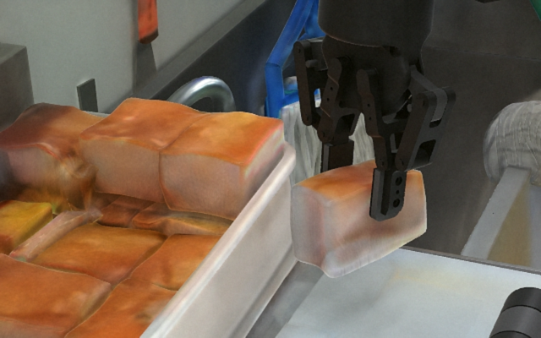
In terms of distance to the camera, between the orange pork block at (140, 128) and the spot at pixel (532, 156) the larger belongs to the spot at pixel (532, 156).
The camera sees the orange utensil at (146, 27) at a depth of 134.1 centimeters.
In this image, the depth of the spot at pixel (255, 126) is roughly 102.8 centimeters.
